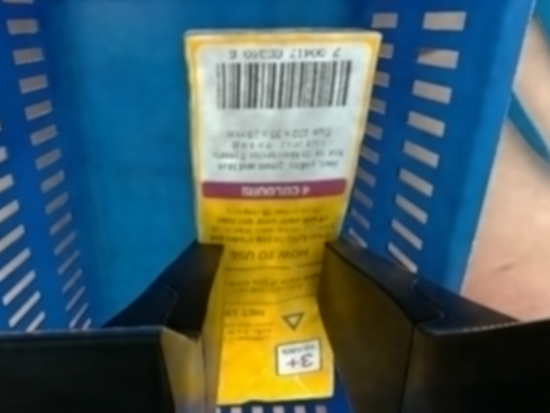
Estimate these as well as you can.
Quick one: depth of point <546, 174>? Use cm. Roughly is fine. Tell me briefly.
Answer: It's roughly 16 cm from the lens.
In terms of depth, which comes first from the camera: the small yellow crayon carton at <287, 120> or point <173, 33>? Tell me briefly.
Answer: That's the small yellow crayon carton at <287, 120>.
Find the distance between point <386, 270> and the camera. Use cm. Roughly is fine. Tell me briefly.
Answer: I'd estimate 8 cm.
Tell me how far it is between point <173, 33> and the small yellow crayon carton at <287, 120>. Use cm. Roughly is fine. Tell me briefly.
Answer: It comes to 6 cm.
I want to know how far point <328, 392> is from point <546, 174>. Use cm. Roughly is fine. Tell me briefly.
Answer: Around 10 cm, point to point.
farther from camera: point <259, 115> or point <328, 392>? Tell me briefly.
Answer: My answer is point <328, 392>.
